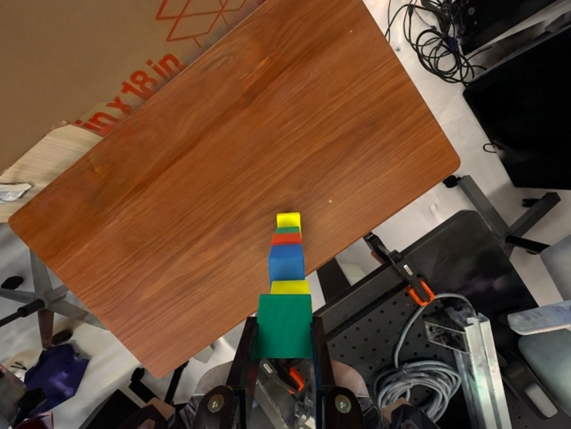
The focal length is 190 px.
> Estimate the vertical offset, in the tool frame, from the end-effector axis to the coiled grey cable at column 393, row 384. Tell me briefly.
You need 244 mm down.
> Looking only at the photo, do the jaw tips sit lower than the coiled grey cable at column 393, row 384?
No.
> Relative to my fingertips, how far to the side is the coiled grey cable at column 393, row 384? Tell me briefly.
Approximately 167 mm right.
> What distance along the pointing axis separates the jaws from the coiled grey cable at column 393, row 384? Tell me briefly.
About 170 mm along the axis.
